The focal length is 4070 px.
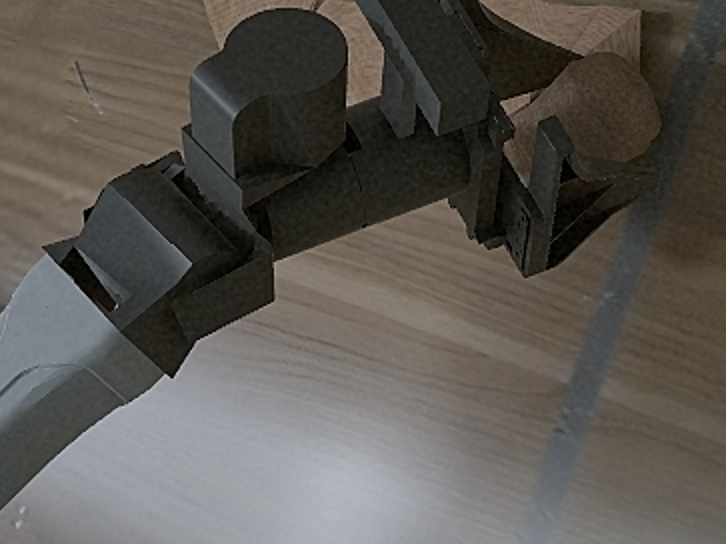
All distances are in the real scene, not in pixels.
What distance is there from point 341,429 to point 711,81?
26.6 cm

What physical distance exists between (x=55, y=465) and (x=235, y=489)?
0.402 ft

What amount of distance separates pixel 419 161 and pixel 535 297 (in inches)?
6.08

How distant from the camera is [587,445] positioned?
1.995 m

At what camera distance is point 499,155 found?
6.229 feet

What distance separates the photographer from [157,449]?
2147 millimetres

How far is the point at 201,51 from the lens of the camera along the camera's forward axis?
218.2 centimetres

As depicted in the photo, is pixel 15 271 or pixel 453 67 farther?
pixel 15 271

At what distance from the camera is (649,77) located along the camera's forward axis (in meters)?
2.016

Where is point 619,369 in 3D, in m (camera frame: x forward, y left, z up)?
(1.993, -0.126, -0.048)

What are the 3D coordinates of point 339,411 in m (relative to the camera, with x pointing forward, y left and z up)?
(2.085, 0.012, -0.071)

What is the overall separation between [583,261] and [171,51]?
0.299 meters

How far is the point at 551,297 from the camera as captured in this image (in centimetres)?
202.4

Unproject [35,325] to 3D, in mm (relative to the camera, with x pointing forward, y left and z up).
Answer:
(1862, 150, -24)

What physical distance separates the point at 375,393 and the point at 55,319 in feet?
0.864

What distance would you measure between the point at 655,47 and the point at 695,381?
17.3cm

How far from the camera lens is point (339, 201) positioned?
1892mm

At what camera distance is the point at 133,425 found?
7.085ft

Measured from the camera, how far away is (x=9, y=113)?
88.65 inches
